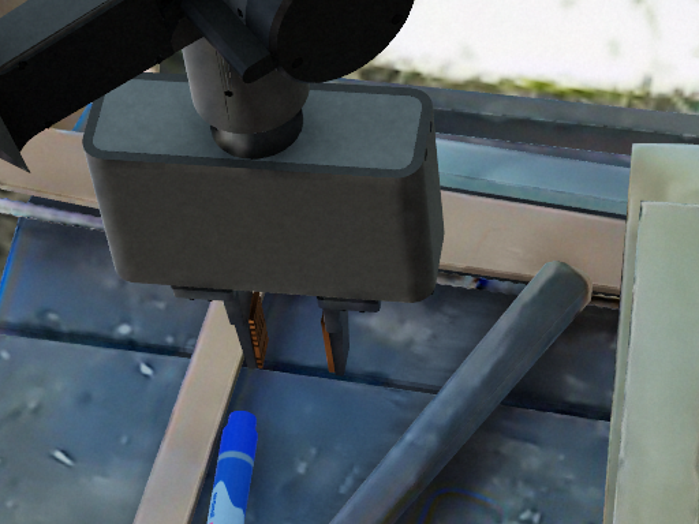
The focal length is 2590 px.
Operator: Looking at this photo, is the pale wooden slat at (657, 513) farther from the camera than the blue marker at (236, 440)?
Robot: nope
Operator: Compare the spot at (66, 160) with the spot at (333, 115): which one is closer to the camera? Tell me briefly.
Robot: Looks like the spot at (333, 115).
Operator: Looking at this photo, what's the depth of the spot at (280, 153) (feet)? Tell me briefly.
Robot: It's 3.4 feet away.
